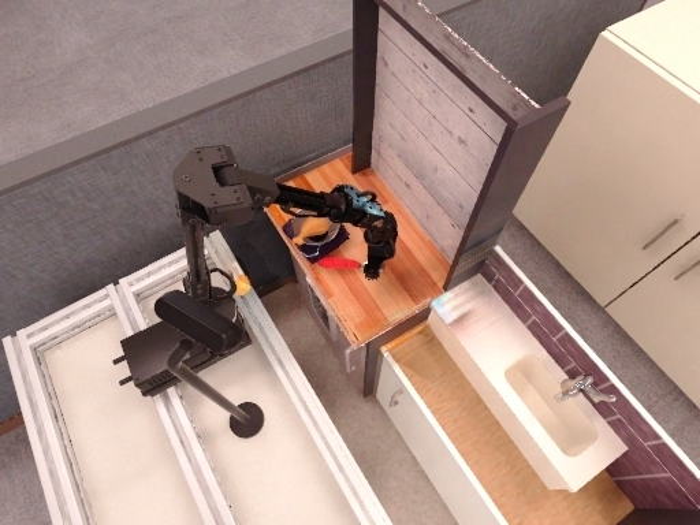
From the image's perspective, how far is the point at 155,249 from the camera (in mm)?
996

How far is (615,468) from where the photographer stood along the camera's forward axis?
75.5cm

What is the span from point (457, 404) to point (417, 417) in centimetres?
10.2

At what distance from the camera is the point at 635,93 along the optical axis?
95.2cm

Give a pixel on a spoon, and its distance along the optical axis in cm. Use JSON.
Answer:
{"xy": [346, 261], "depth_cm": 84.4}

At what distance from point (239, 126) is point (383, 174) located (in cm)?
30.7

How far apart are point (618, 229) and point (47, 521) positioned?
1674 mm

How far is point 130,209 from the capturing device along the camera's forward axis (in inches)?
34.26

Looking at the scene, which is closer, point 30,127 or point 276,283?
point 276,283

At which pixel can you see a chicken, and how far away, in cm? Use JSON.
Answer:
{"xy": [323, 224], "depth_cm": 85.4}

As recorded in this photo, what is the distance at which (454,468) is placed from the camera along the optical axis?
0.842 meters

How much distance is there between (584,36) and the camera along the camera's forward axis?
1269 mm

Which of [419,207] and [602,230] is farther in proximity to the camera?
[602,230]

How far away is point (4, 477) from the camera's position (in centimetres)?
118.8

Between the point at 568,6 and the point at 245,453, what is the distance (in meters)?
1.275

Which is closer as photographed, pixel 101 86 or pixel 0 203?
pixel 0 203

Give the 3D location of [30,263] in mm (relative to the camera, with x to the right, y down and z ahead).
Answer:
(-610, 1, 840)

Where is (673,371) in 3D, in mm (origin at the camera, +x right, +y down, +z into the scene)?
(901, 303, 1226)

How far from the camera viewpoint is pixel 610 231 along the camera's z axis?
118.8 cm
